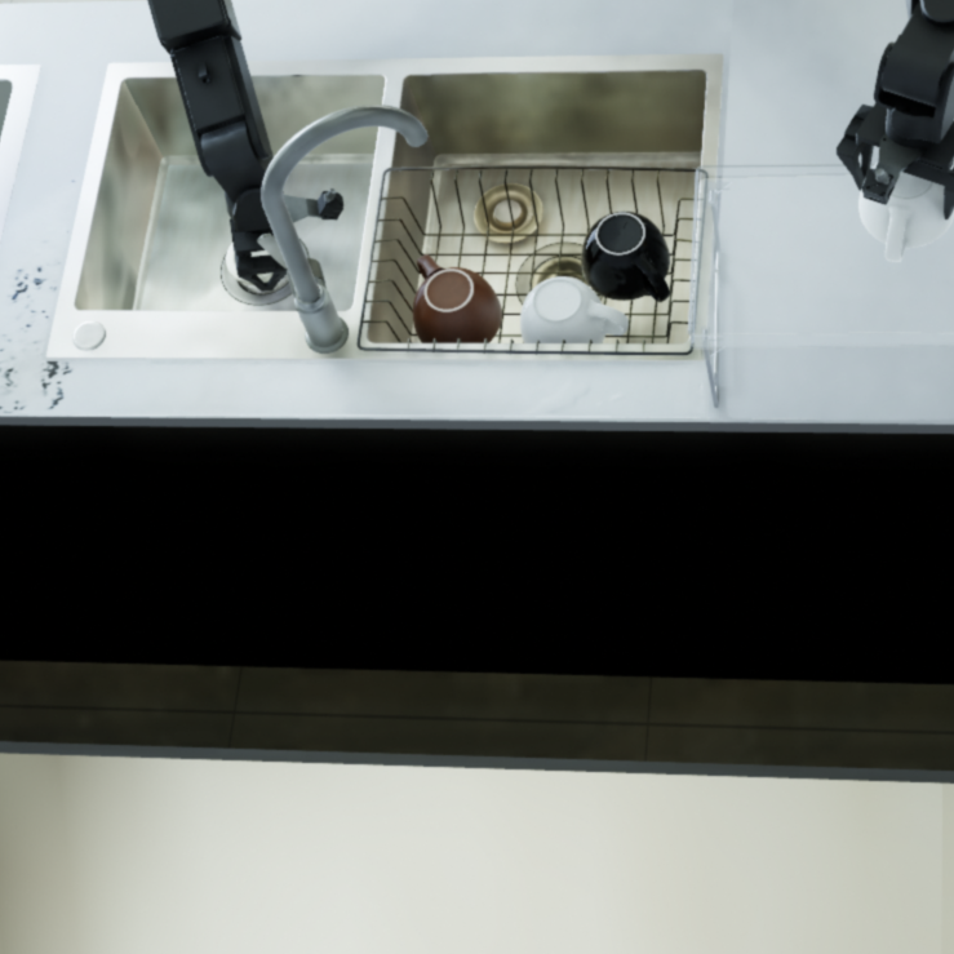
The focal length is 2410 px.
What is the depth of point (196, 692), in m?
3.519
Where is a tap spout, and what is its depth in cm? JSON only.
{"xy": [300, 150], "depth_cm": 249.0}
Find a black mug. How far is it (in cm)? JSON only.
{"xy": [619, 245], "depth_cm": 280.1}
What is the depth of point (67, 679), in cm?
355.8
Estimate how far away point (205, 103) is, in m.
2.823
